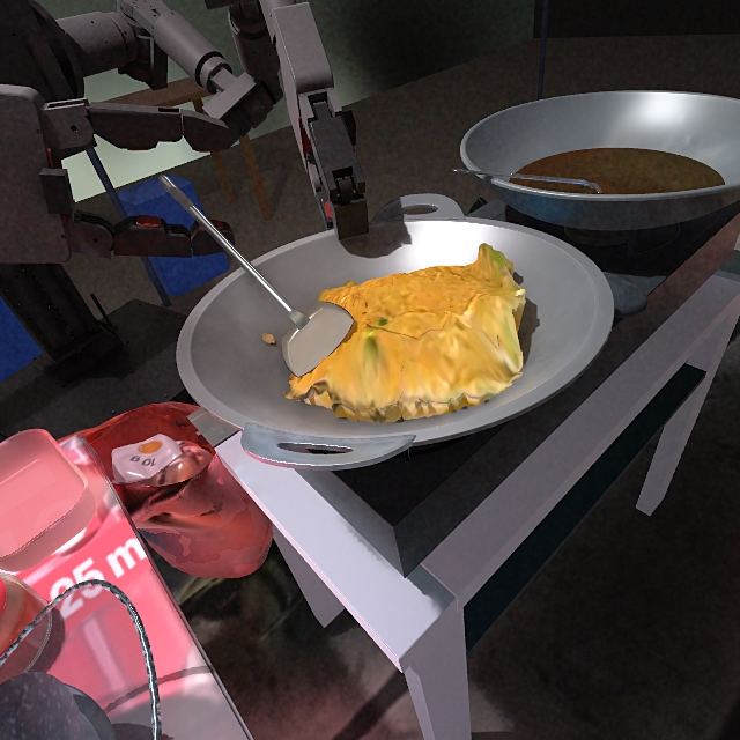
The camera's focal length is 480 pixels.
Please tell me the depth of the metal spatula seen at x=306, y=343 as seen from the camera. Tell me briefly.
Answer: That's 484 millimeters.
Please tell me the depth of the point at x=258, y=370 as seen from the camera. Tell me briefly.
Answer: That's 465 millimeters.
Please tell me the depth of the point at x=346, y=359 as seen from the camera. Tell me briefly.
Answer: That's 431 millimeters.
Please tell me the depth of the point at x=8, y=43 as seen from the camera. Tell me briefly.
Answer: That's 767 millimeters.
Please tell me the depth of the point at x=38, y=323 as seen from the camera. Tell me briefly.
Answer: That's 1180 millimeters.
Please tell me the depth of the point at x=104, y=337 as seen from the camera. Tell me briefly.
Answer: That's 1324 millimeters.
Range to the point at x=275, y=260? Tell me briefly.
Answer: It's 565 millimeters away.
From this vantage point, how far off is the point at x=653, y=224? Tell me briefly.
Answer: It's about 551 millimeters away.
